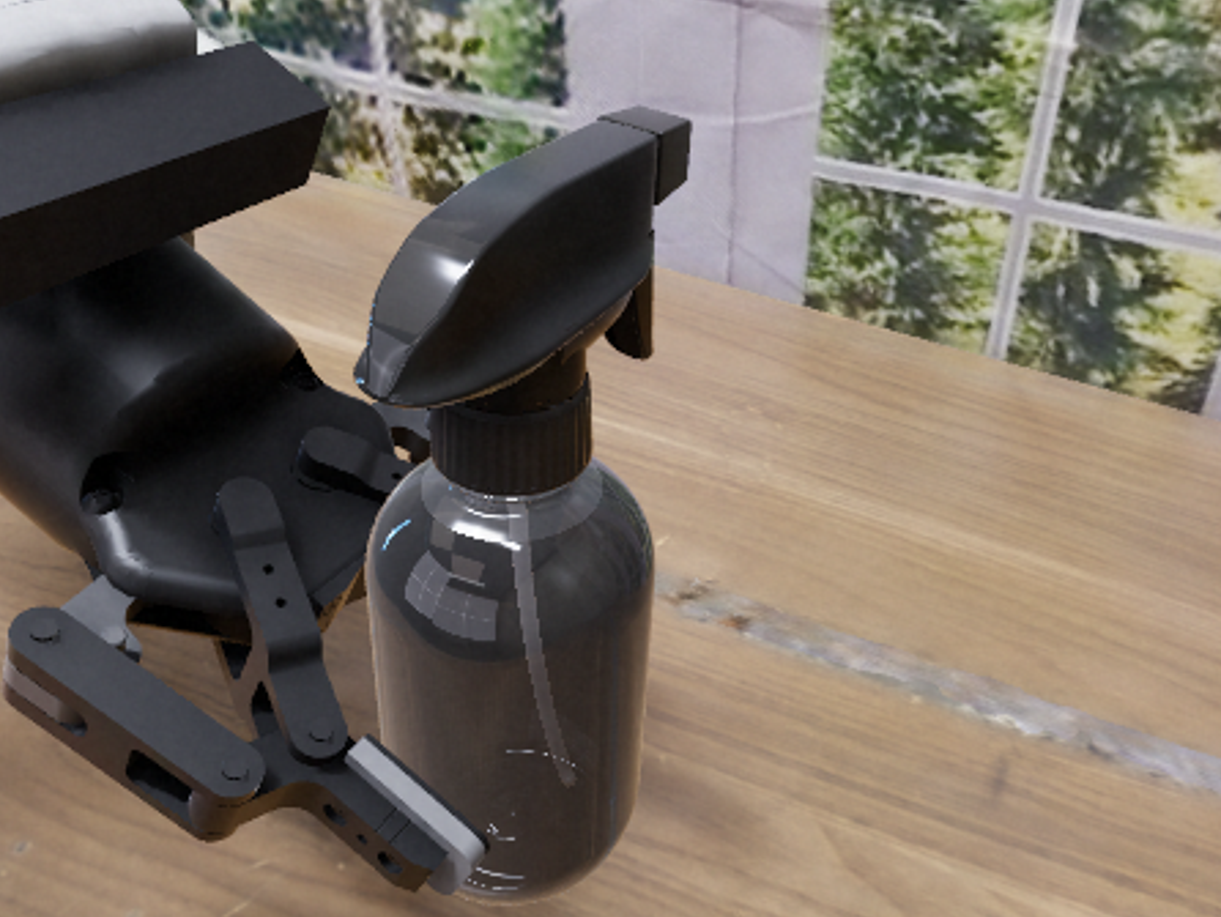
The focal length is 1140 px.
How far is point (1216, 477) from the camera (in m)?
0.572
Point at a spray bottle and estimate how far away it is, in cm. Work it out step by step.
Pixel: (510, 710)
Opposite edges: (375, 681), (646, 681)
Apparent span = 646 − 375 = 271 px
Real span ≈ 5.9 cm
Depth = focal length × real span ÷ apparent span = 1140 × 5.9 ÷ 271 = 24.8 cm
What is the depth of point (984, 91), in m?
0.578
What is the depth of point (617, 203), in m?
0.222
